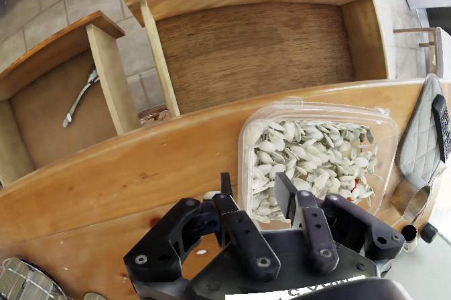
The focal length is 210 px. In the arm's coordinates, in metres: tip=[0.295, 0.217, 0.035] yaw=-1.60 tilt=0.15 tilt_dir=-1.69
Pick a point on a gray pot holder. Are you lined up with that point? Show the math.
Gray pot holder: pixel (420, 144)
Where the gripper would land: (250, 180)
Error right in the image ≈ 0.354 m
Error up in the image ≈ 0.015 m
Image right, in the arm's axes = (cos(yaw), sin(yaw)) = (cos(-1.60), sin(-1.60)) = (-0.029, -1.000)
Image up, in the arm's axes = (-sin(yaw), cos(yaw)) = (1.000, -0.029)
Move = error right · image right + error up · image up = 0.354 · (-0.029, -1.000) + 0.015 · (1.000, -0.029) = (0.005, -0.354) m
New position = tip + move = (0.295, 0.217) + (0.005, -0.354) = (0.300, -0.137) m
Length of the move = √(0.005² + (-0.354)²) = 0.354 m
Lined up (within 0.02 m)? 0.354 ≥ 0.02, so no
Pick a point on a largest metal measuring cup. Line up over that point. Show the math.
Largest metal measuring cup: pixel (410, 190)
Where the gripper would land: (250, 180)
Error right in the image ≈ 0.317 m
Error up in the image ≈ -0.060 m
Image right, in the arm's axes = (cos(yaw), sin(yaw)) = (cos(-1.60), sin(-1.60)) = (-0.029, -1.000)
Image up, in the arm's axes = (-sin(yaw), cos(yaw)) = (1.000, -0.029)
Move = error right · image right + error up · image up = 0.317 · (-0.029, -1.000) + (-0.060) · (1.000, -0.029) = (-0.069, -0.315) m
New position = tip + move = (0.295, 0.217) + (-0.069, -0.315) = (0.226, -0.098) m
Length of the move = √((-0.069)² + (-0.315)²) = 0.322 m
Already lined up (within 0.02 m)? 0.322 ≥ 0.02, so no
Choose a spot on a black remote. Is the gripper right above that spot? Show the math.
Black remote: pixel (441, 116)
Where the gripper would land: (250, 180)
Error right in the image ≈ 0.396 m
Error up in the image ≈ 0.080 m
Image right, in the arm's axes = (cos(yaw), sin(yaw)) = (cos(-1.60), sin(-1.60)) = (-0.029, -1.000)
Image up, in the arm's axes = (-sin(yaw), cos(yaw)) = (1.000, -0.029)
Move = error right · image right + error up · image up = 0.396 · (-0.029, -1.000) + 0.080 · (1.000, -0.029) = (0.069, -0.398) m
New position = tip + move = (0.295, 0.217) + (0.069, -0.398) = (0.364, -0.181) m
Length of the move = √(0.069² + (-0.398)²) = 0.404 m
Lined up (within 0.02 m)? 0.404 ≥ 0.02, so no
